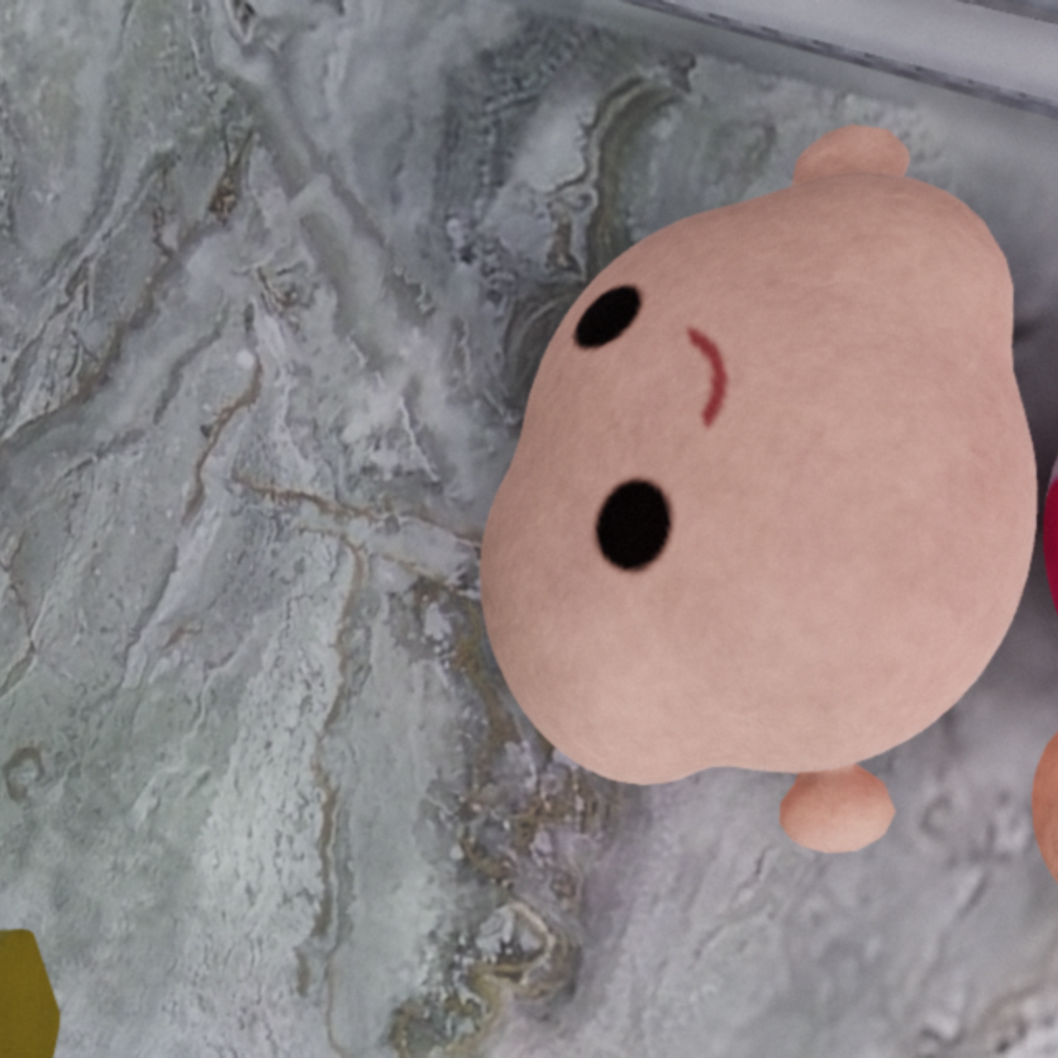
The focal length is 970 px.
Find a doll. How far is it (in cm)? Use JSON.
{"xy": [723, 478], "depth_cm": 13.1}
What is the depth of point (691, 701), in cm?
14.4
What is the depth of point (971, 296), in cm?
13.8
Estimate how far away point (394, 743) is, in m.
0.232
